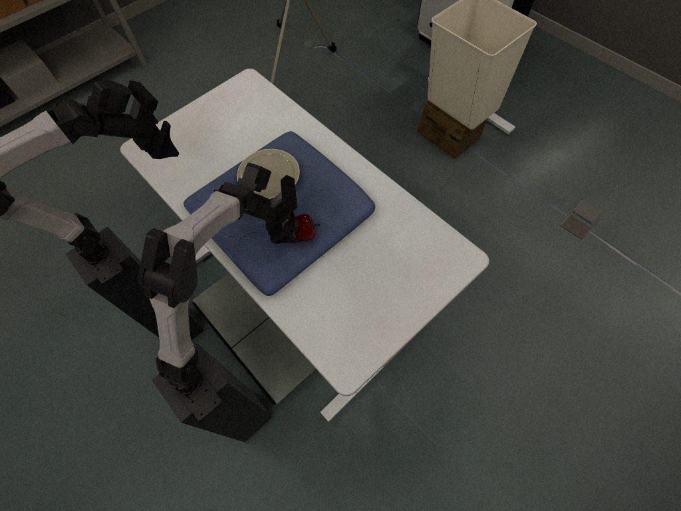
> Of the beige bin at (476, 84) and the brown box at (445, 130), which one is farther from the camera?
My answer is the brown box.
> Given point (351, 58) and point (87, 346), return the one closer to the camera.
Looks like point (87, 346).
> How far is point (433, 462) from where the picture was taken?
The camera is 1.62 metres from point (433, 462).
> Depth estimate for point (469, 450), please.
1.64 metres or so.
